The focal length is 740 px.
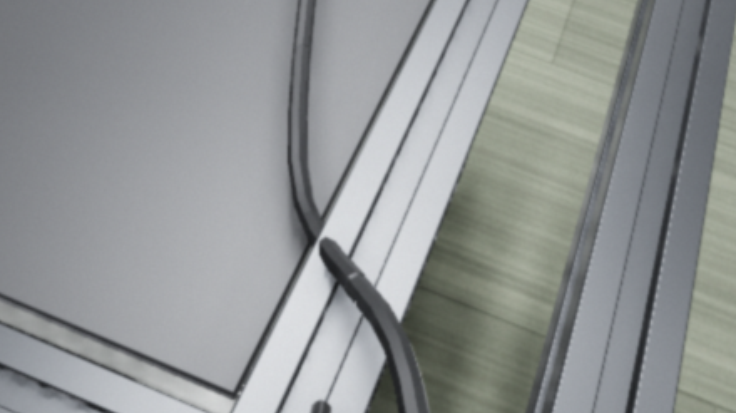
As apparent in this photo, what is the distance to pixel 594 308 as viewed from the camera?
19.8cm

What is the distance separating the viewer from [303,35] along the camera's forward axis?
257 mm

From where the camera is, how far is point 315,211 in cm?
21.3

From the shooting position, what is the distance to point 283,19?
0.892 feet

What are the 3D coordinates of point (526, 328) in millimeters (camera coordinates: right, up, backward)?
(220, -170, -1027)

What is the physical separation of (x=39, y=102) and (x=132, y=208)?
0.052 metres

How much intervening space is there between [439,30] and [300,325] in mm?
113

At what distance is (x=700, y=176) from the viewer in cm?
22.5

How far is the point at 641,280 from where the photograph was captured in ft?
0.688

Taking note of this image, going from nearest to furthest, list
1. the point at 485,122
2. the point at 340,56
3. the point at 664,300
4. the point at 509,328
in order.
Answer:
the point at 664,300, the point at 340,56, the point at 509,328, the point at 485,122

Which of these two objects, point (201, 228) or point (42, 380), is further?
point (201, 228)

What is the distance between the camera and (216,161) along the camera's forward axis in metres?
0.237

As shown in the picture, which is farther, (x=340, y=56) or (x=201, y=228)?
(x=340, y=56)

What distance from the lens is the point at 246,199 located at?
23.1cm

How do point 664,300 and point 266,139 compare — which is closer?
point 664,300

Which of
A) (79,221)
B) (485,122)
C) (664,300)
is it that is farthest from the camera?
(485,122)

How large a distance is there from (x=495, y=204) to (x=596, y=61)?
1.234 feet

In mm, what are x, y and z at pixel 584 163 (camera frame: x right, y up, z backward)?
(350, 70, -1185)

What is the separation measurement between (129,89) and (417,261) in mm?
118

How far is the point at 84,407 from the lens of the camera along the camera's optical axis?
0.206m

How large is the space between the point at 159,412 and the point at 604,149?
0.164m

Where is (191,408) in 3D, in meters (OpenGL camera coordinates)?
(-0.048, -0.055, -0.203)

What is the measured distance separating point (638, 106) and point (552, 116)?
3.356 feet
